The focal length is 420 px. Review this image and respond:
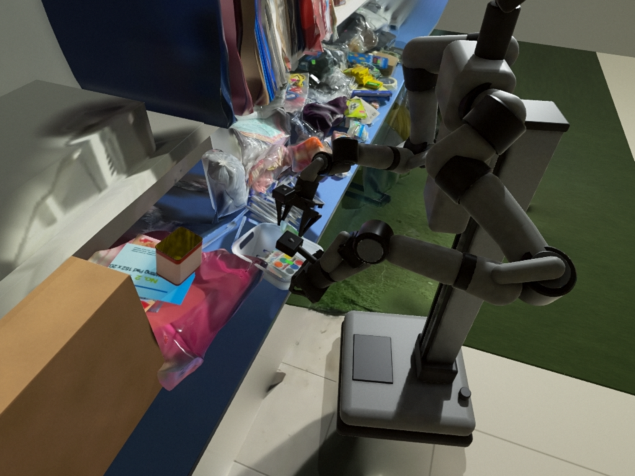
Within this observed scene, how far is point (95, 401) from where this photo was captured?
0.719 metres

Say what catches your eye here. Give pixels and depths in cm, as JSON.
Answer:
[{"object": "tin box", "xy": [182, 243], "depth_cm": 110.7}, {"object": "purple cloth", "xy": [323, 112], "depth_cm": 163.7}, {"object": "pink plastic packaging", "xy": [201, 323], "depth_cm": 102.3}]

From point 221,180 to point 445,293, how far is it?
74.2 centimetres

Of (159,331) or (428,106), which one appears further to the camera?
(428,106)

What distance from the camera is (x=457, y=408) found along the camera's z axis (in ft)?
4.883

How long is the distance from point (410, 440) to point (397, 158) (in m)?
1.026

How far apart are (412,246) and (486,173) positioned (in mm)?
194

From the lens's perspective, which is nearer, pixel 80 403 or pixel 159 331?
pixel 80 403

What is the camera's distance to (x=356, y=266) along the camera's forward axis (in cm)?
78.8

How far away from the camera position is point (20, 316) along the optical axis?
65.2 centimetres

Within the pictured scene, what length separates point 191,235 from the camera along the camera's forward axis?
1.071 metres

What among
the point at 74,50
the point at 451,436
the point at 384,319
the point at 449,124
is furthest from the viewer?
the point at 384,319

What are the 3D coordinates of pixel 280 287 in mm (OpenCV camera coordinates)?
(-97, 130, 1118)

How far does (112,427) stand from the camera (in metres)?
0.786

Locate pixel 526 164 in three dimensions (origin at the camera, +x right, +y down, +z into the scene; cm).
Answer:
(46.5, -16.3, 94.3)

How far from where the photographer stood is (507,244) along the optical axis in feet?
2.374

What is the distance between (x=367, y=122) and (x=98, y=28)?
1.106 meters

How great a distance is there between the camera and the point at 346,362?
5.308ft
